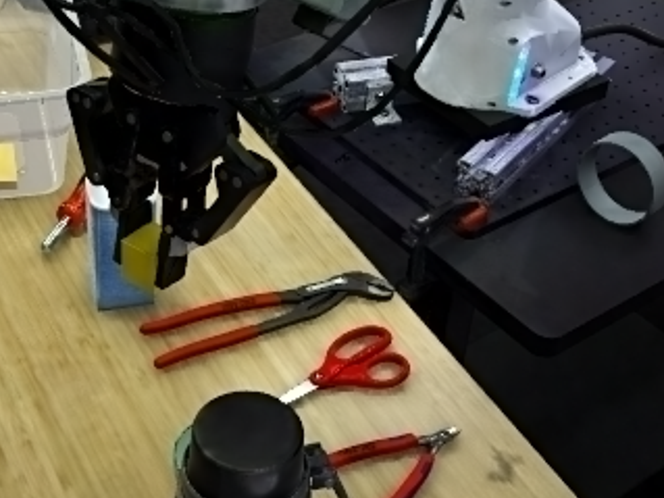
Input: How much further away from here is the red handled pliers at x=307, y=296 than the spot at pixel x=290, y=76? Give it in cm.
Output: 54.3
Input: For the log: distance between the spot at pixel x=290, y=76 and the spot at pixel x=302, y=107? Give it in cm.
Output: 81.9
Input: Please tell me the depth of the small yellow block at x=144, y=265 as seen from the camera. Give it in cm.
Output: 71.1
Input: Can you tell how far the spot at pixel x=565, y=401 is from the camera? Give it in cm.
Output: 195.1
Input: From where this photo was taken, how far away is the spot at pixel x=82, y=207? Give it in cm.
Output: 120.2
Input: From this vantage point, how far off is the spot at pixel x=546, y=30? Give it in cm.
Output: 134.2
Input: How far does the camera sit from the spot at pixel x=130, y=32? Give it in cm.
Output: 62.1
